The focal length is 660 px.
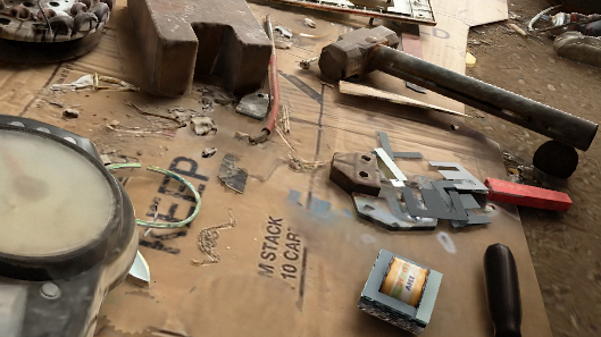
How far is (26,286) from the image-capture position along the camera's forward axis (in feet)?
1.028

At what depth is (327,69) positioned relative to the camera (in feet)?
2.253

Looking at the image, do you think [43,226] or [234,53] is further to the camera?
[234,53]

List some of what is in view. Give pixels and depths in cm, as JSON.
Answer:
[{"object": "hammer", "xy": [385, 58], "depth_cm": 69.3}, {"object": "white plastic plate", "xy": [412, 1], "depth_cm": 88.4}, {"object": "thin red rod", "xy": [270, 73], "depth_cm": 65.7}, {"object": "screwdriver", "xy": [503, 286], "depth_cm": 45.1}, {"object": "rusty metal block", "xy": [174, 15], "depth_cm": 60.3}, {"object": "round metal disc", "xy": [25, 16], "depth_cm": 57.3}]

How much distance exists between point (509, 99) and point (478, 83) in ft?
0.113

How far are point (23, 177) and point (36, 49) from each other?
28.6 centimetres

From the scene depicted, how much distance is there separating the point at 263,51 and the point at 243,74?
0.028 metres

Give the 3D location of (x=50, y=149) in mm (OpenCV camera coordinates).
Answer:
(-147, -11, 385)

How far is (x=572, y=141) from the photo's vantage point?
0.614m

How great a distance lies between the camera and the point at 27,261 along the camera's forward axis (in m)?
0.312

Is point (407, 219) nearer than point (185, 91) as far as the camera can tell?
Yes

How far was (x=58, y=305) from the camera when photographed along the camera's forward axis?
0.313 meters

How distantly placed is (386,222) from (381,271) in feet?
0.250

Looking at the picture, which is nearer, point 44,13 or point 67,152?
point 67,152

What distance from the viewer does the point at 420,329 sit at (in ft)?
1.349

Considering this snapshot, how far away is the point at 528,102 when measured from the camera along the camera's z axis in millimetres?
632

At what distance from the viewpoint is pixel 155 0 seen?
0.621 metres

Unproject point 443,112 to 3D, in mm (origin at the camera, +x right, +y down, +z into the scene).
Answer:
(141, -55, 657)
